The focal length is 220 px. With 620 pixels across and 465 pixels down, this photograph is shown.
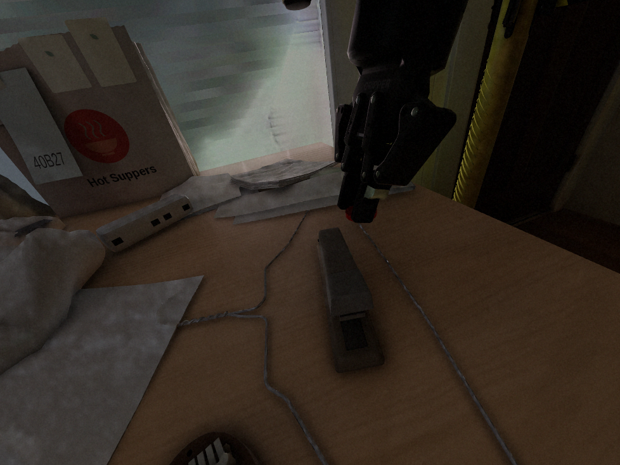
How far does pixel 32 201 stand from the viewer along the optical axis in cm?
49.5

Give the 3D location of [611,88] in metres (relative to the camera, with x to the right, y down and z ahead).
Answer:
(1.401, -0.670, 1.023)

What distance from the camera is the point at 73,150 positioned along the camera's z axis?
430 millimetres

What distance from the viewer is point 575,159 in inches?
47.43

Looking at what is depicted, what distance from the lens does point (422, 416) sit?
0.404 feet

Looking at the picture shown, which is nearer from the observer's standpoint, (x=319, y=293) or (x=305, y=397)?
(x=305, y=397)

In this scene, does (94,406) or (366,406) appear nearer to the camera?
(366,406)

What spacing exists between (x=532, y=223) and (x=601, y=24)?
0.92 meters

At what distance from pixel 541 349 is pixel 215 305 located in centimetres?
24.9

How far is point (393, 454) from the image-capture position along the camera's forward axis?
11.3cm

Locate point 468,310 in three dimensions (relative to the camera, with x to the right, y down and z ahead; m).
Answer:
(0.122, 0.059, 0.169)

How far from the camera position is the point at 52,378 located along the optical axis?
0.18 m

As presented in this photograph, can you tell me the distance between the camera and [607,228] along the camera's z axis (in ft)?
3.96

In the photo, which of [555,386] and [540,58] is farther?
[540,58]

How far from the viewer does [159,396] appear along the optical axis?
0.16 m

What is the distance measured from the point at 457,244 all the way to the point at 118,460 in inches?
11.98

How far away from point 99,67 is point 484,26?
1017mm
